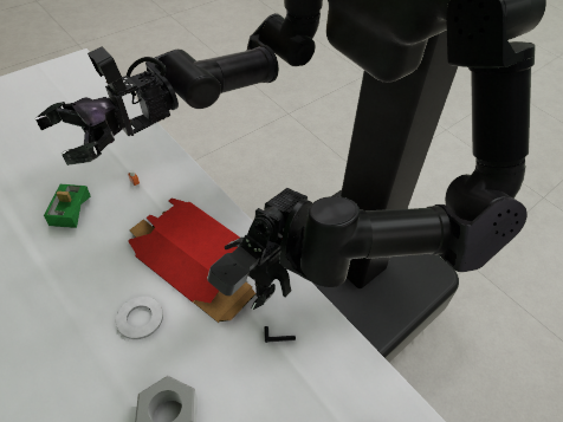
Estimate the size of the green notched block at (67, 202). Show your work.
Real size ~ 9.5 cm
Endpoints: (57, 226), (76, 185)
Size in the image = sqrt((76 - 57)**2 + (226 - 185)**2) = 45 px
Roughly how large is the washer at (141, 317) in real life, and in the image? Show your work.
Real size ~ 8.3 cm
Endpoints: (115, 317), (162, 317)
Size in the image = 162 - 115 = 47 px
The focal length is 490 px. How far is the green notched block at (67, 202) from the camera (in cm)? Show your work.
Depth = focal length * real size / size in the image = 490 * 9.5 / 45 = 103.4 cm
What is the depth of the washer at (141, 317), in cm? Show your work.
Depth = focal length * real size / size in the image = 490 * 8.3 / 47 = 86.5 cm
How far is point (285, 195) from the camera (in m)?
0.792
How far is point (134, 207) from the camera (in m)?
1.067
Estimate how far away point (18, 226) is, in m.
1.009
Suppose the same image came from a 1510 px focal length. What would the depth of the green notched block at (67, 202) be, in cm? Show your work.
Depth = focal length * real size / size in the image = 1510 * 9.5 / 45 = 318.8 cm
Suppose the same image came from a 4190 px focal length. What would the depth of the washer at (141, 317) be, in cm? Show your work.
Depth = focal length * real size / size in the image = 4190 * 8.3 / 47 = 739.9 cm
